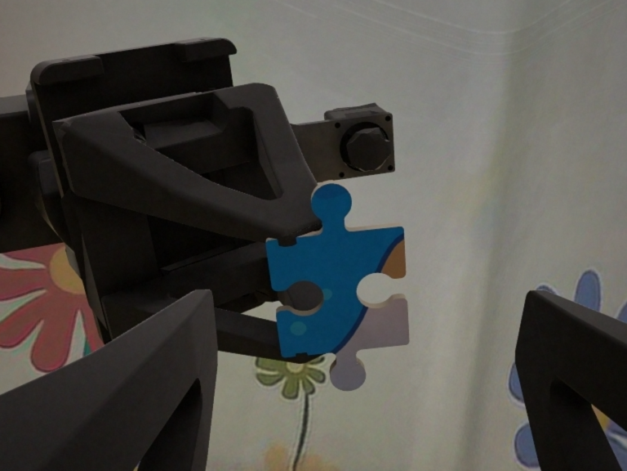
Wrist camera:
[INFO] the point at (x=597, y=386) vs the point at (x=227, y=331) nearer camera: The point at (x=597, y=386)
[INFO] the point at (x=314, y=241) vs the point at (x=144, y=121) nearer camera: The point at (x=314, y=241)
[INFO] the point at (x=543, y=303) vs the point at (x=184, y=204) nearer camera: The point at (x=543, y=303)
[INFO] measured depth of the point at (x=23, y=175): 25.3 centimeters
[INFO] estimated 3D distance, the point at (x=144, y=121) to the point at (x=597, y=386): 14.3 centimeters
